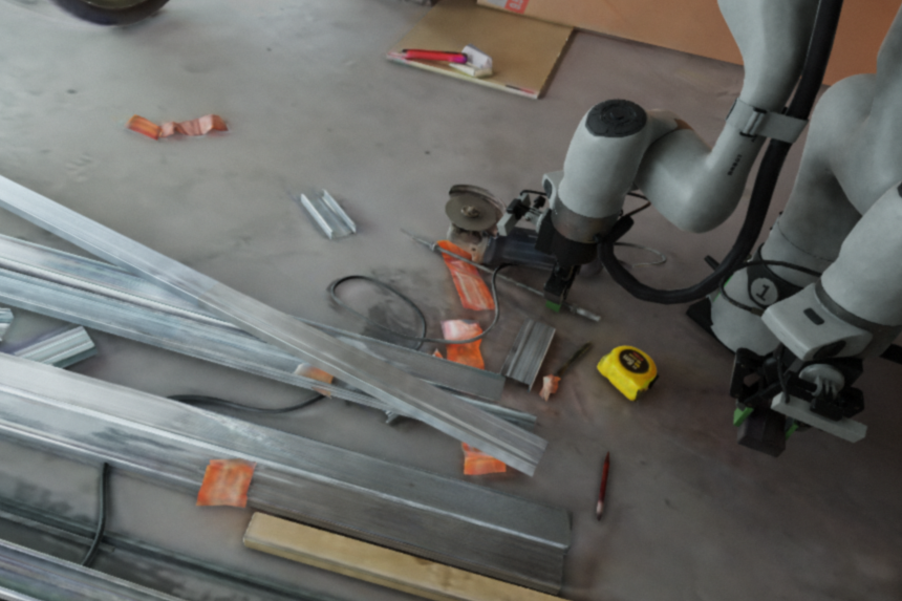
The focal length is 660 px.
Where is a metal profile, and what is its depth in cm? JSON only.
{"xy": [132, 450], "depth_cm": 79.0}
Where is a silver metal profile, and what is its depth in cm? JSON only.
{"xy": [227, 305], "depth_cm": 92.6}
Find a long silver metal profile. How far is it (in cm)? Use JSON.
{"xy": [178, 340], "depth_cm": 92.4}
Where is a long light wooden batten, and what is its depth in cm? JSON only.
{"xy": [499, 598], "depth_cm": 70.6}
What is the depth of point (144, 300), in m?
0.950
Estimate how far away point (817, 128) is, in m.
0.874
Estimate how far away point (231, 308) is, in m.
0.922
